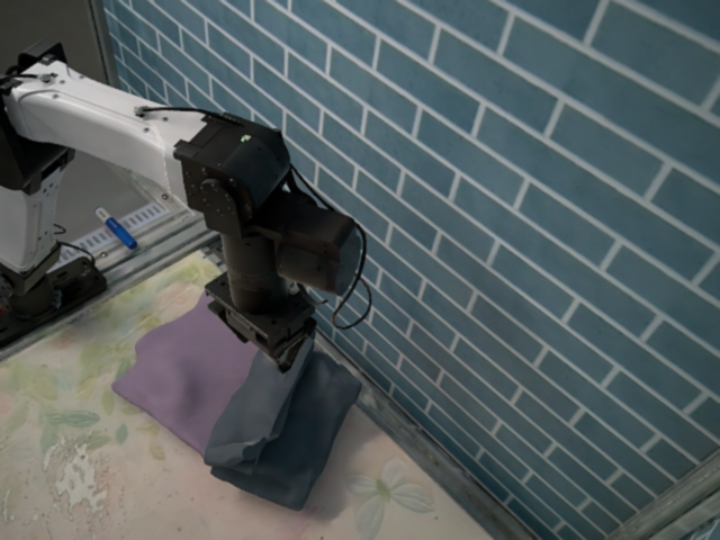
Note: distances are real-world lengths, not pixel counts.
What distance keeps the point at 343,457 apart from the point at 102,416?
0.321 meters

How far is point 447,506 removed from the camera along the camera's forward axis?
813 mm

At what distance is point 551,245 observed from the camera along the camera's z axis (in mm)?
564

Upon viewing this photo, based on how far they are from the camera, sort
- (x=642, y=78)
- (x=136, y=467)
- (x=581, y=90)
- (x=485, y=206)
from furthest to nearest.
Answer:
1. (x=136, y=467)
2. (x=485, y=206)
3. (x=581, y=90)
4. (x=642, y=78)

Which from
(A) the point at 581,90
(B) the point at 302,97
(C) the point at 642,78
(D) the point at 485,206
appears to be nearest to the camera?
(C) the point at 642,78

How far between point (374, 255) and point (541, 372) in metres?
0.242

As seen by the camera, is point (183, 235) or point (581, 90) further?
point (183, 235)

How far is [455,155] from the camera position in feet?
1.947

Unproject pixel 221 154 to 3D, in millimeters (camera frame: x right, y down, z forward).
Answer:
(-111, -92, 509)

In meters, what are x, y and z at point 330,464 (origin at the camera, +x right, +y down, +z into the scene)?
(-0.039, 0.253, 0.832)

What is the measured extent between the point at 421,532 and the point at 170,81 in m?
0.721

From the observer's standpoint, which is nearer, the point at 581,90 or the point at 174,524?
the point at 581,90

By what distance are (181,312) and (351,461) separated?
339 millimetres

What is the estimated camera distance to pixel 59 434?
817 mm

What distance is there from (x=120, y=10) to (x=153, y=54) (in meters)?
0.084

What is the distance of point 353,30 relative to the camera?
23.92 inches

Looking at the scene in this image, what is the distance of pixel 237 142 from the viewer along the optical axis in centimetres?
52.0

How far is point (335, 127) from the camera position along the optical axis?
706 mm

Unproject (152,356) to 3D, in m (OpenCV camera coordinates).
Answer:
(-0.280, 0.116, 0.861)

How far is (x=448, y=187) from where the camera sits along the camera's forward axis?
2.039ft

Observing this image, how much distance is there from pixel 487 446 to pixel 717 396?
1.119ft

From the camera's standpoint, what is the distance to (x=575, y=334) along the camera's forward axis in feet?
1.964

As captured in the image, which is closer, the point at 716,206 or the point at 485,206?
the point at 716,206
